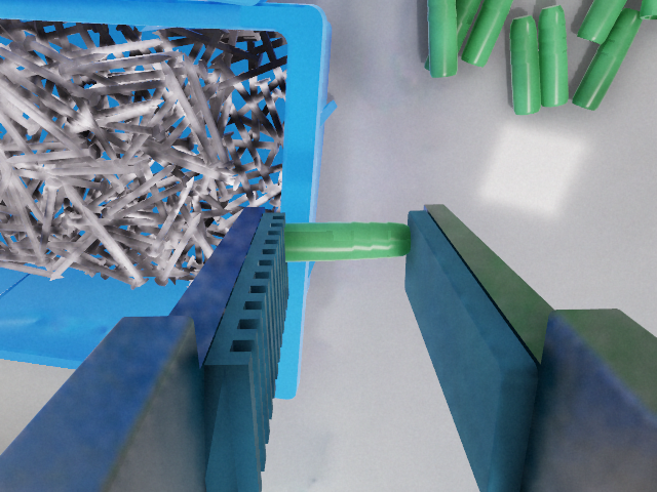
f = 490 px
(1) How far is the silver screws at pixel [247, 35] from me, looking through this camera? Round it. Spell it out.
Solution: thirteen centimetres
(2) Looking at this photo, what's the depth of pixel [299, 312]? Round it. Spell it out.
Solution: twelve centimetres
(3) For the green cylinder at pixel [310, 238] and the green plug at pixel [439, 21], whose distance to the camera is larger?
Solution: the green plug
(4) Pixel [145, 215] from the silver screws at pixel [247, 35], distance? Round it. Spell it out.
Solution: six centimetres
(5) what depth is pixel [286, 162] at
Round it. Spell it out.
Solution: ten centimetres
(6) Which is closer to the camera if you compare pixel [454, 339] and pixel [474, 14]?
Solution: pixel [454, 339]
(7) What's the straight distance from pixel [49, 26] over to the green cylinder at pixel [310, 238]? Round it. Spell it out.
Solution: twelve centimetres
